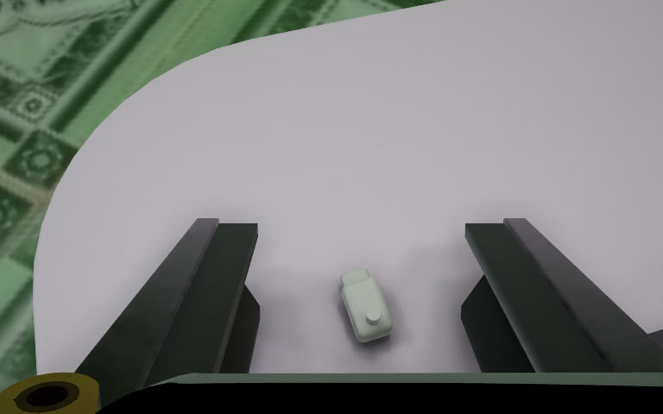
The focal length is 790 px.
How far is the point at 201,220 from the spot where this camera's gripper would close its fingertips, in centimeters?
3.3

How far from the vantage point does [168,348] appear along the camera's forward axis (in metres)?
0.10

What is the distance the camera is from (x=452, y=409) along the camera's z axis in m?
0.02

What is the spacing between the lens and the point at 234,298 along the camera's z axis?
0.12m

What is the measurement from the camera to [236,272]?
0.13 m

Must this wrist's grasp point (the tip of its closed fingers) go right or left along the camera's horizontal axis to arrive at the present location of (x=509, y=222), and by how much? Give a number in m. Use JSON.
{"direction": "right", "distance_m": 0.028}

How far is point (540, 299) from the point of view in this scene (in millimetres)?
116

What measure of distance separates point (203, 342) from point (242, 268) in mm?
28

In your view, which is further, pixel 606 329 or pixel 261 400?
pixel 606 329

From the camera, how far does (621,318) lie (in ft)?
0.35

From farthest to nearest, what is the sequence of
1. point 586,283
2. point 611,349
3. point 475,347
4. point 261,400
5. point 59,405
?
point 475,347
point 586,283
point 611,349
point 59,405
point 261,400

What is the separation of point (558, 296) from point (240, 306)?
0.06 m

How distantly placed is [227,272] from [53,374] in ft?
0.15

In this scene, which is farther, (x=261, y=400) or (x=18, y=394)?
(x=18, y=394)

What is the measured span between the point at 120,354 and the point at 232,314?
0.81 inches

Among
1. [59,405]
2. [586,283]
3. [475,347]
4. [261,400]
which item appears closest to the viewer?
[261,400]

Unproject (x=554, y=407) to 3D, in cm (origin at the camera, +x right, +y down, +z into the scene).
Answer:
(0.6, 0.5, 2.1)

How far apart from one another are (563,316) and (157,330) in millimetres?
55

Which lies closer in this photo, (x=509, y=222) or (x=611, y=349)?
(x=611, y=349)

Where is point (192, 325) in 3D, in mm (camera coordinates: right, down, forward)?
(-19, 16, 107)

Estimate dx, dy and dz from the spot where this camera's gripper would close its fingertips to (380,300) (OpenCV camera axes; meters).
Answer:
(0.004, 0.006, 0.000)

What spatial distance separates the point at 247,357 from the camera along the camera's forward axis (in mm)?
135

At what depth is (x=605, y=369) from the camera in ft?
0.31

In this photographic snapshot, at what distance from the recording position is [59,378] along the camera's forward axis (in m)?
0.08

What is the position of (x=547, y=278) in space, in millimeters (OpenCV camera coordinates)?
(34, 11, 122)

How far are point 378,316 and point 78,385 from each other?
0.263 ft
